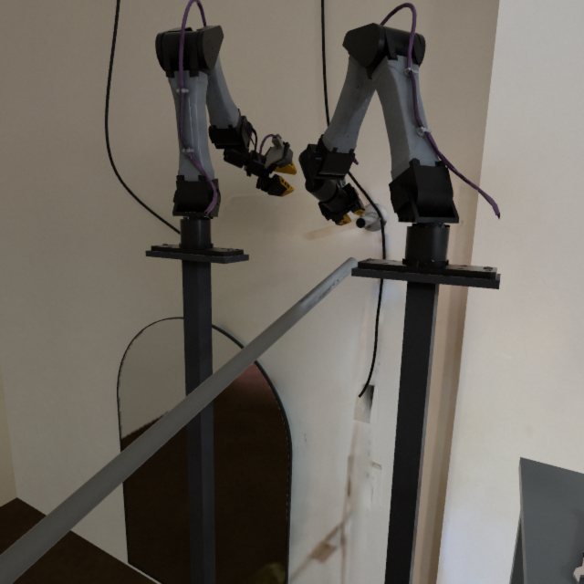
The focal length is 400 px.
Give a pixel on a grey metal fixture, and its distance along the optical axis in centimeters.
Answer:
(373,215), 104.1 centimeters

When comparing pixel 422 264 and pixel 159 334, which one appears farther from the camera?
pixel 159 334

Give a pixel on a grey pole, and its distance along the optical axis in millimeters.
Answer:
(67, 512), 462 millimeters

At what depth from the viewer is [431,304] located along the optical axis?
0.599 meters

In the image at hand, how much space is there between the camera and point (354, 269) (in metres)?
0.627

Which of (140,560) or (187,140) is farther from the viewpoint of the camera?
(140,560)

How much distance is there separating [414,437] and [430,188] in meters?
0.394

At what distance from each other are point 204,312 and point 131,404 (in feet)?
3.485

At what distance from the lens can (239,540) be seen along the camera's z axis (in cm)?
150.0

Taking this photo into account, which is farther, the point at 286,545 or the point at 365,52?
the point at 286,545

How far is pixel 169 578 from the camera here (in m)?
1.743

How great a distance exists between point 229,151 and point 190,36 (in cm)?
32.4

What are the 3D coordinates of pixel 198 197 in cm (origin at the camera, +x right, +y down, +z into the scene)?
(-18.7, -18.9, 79.3)

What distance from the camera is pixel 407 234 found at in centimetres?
60.5

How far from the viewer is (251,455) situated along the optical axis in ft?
4.608

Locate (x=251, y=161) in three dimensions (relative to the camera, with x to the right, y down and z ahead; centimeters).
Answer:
(-10.6, -34.2, 103.2)

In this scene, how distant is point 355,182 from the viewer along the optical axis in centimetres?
106.5

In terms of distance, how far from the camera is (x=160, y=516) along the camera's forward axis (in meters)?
1.705

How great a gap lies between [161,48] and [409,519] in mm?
930
